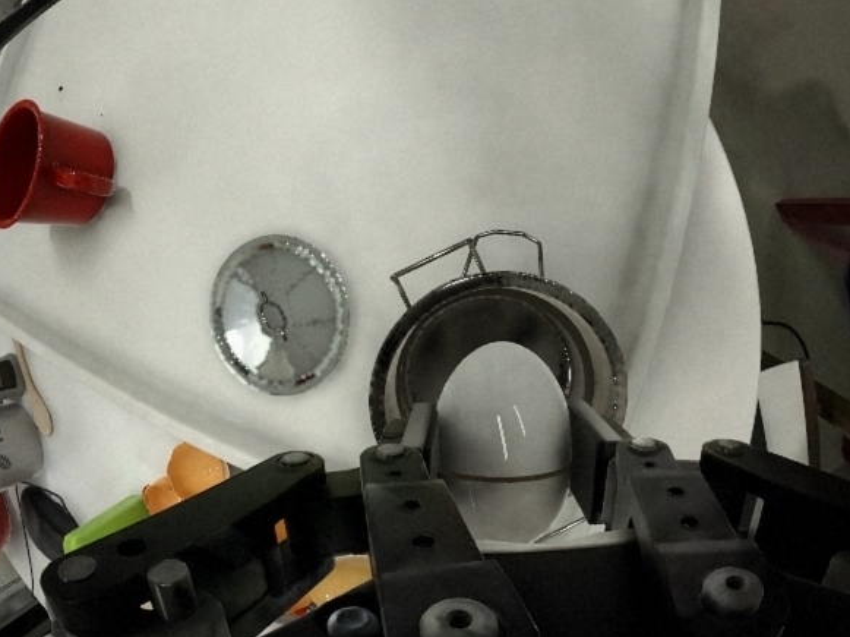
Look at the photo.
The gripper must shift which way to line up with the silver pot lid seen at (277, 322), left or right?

Left.

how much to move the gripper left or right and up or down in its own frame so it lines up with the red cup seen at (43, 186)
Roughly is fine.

Left: 28 cm; up: 11 cm.

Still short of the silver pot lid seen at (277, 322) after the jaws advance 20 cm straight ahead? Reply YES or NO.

NO.

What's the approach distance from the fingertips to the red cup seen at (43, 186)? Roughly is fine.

About 9 cm.

